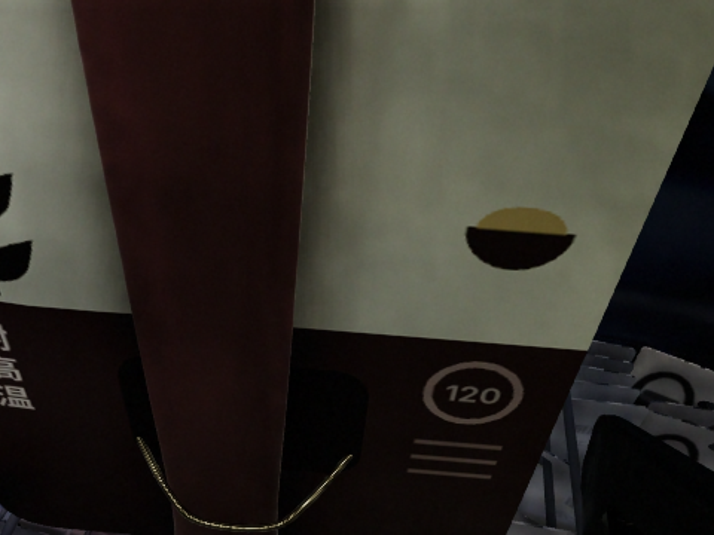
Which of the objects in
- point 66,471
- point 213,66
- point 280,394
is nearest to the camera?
point 213,66

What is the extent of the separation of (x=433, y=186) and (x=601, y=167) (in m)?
0.01

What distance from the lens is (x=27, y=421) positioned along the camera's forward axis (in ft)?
0.26

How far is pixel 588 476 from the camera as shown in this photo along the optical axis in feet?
0.34

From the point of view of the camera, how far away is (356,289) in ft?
0.20

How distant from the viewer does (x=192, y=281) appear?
5.5cm

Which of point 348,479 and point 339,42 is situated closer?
point 339,42

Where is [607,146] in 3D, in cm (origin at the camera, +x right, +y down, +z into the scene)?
(1.9, -0.9, 5.2)

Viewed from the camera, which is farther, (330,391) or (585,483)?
(585,483)

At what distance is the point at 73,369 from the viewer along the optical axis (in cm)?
7.2

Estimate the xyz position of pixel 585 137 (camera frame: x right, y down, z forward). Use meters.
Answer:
(0.018, -0.010, 0.052)

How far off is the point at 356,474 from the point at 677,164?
35.5 centimetres

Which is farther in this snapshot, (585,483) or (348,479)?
(585,483)

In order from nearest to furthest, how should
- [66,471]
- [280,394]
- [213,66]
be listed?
1. [213,66]
2. [280,394]
3. [66,471]

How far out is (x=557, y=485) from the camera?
35.9 centimetres

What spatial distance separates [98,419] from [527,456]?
5.1 centimetres

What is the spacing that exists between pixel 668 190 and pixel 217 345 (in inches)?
15.15

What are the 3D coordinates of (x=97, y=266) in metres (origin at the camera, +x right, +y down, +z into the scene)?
(-0.025, 0.000, 0.062)

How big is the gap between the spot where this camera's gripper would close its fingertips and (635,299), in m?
0.40

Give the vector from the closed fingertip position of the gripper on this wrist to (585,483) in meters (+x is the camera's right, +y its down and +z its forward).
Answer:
(0.045, 0.006, 0.006)

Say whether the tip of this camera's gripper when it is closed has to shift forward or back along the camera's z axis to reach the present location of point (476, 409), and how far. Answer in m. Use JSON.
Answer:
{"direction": "back", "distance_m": 0.025}

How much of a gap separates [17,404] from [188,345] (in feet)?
0.10

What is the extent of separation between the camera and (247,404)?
0.212 feet

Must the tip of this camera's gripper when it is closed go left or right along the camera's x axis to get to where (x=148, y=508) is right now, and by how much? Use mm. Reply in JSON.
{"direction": "left", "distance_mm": 18}

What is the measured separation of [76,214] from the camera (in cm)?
5.8

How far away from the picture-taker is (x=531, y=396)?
72 mm

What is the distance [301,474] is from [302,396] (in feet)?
0.05
